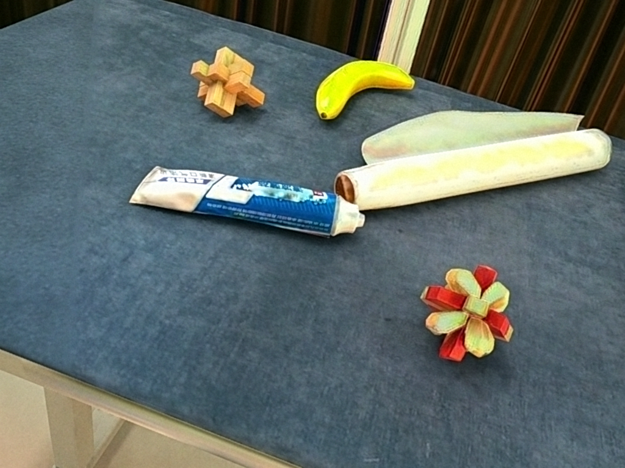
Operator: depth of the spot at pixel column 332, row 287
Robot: The distance between the lens and the spot at pixel column 332, row 287 is 0.475 meters.
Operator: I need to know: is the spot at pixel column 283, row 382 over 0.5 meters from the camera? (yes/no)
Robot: no
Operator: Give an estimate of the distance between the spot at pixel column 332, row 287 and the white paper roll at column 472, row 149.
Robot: The distance of the spot at pixel column 332, row 287 from the white paper roll at column 472, row 149 is about 0.240 meters.
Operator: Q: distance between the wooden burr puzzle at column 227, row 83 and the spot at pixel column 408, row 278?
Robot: In the real scene, the wooden burr puzzle at column 227, row 83 and the spot at pixel column 408, row 278 are separated by 0.292 meters, point to point.
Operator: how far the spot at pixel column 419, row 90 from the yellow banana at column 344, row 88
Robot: Between the spot at pixel column 419, row 90 and the yellow banana at column 344, row 88, the distance is 0.159 meters.
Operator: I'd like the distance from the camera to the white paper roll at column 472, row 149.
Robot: The distance between the lens and the white paper roll at column 472, row 149 is 0.614 meters.
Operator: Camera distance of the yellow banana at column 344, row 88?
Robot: The distance from the camera to the yellow banana at column 344, row 88 is 0.704 meters.
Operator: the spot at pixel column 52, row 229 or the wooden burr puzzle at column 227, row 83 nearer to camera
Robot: Of the two, the spot at pixel column 52, row 229 and the wooden burr puzzle at column 227, row 83, the one nearest the camera is the spot at pixel column 52, row 229.
